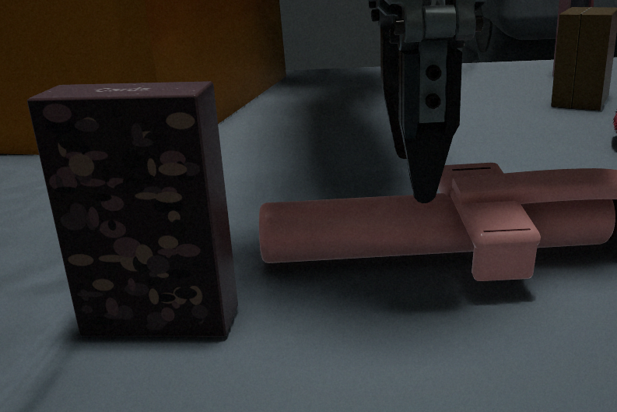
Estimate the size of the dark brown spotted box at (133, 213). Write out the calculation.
Real span ≈ 9.1 cm
Edge pixels: (119, 83), (147, 336)
Span in pixels = sqrt((147 - 119)^2 + (336 - 83)^2) = 255 px
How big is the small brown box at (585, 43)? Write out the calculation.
Real span ≈ 8.5 cm
Edge pixels: (580, 108), (589, 7)
Span in pixels = sqrt((589 - 580)^2 + (108 - 7)^2) = 101 px
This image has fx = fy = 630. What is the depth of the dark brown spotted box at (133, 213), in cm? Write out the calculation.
Distance from the camera = focal length * real span / span in pixels = 630 * 9.1 / 255 = 22.5 cm
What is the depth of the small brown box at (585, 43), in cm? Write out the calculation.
Distance from the camera = focal length * real span / span in pixels = 630 * 8.5 / 101 = 53.0 cm
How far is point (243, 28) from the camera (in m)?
0.559
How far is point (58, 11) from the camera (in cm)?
40.5
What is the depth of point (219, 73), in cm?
50.9
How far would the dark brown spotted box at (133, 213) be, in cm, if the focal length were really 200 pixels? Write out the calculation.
Distance from the camera = focal length * real span / span in pixels = 200 * 9.1 / 255 = 7.1 cm
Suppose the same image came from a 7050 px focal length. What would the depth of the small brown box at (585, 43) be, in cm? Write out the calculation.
Distance from the camera = focal length * real span / span in pixels = 7050 * 8.5 / 101 = 593.3 cm
